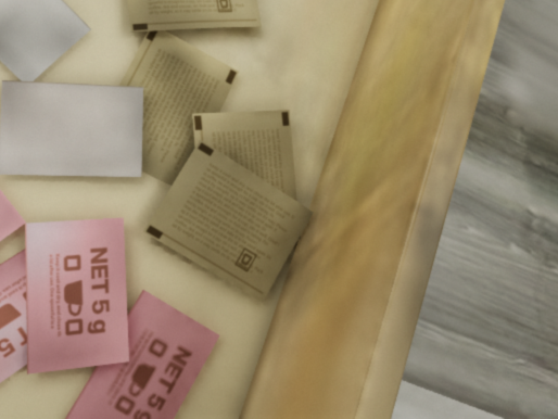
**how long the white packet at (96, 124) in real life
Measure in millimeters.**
58

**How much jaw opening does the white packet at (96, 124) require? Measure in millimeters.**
39

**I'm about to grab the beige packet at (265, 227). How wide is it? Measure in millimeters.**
62

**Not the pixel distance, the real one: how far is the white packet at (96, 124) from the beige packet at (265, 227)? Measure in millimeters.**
86

